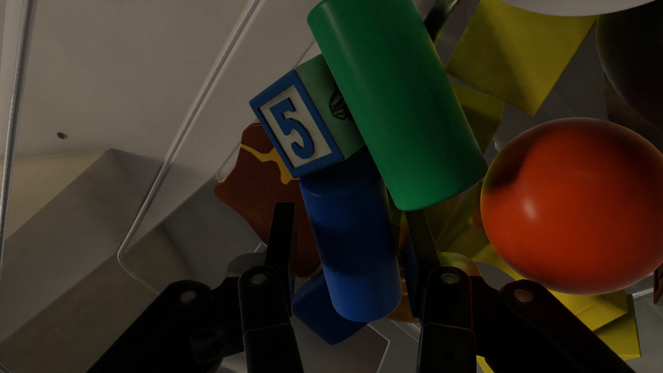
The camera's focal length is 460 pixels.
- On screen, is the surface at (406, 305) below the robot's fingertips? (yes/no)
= yes
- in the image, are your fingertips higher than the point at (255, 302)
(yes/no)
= yes
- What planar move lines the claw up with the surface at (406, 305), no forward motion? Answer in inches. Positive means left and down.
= -1.1, 2.1
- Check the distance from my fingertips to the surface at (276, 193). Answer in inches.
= 1.6
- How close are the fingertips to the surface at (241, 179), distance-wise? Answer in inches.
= 2.3
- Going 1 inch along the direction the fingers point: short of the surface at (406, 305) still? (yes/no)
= no
